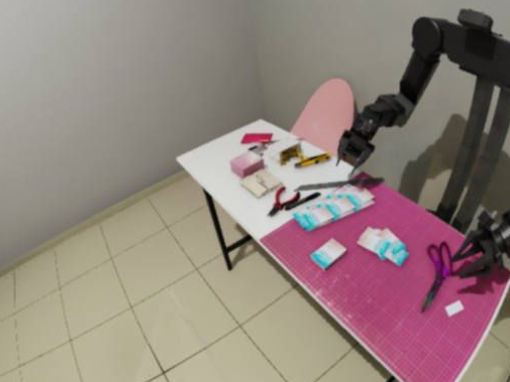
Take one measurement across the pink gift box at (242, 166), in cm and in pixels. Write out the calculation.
Physical size ≈ 11.8 cm
Opposite edges: (232, 172), (261, 157)
Size in the image = √((261 − 232)² + (172 − 157)²) = 33 px
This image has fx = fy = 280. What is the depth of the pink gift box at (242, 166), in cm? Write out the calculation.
Depth = focal length × physical size / size in the image = 280 × 11.8 / 33 = 100.1 cm
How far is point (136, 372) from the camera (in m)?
1.178
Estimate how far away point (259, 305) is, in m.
1.390
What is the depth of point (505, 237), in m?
0.355
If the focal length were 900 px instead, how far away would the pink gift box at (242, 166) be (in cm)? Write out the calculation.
Depth = focal length × physical size / size in the image = 900 × 11.8 / 33 = 321.8 cm
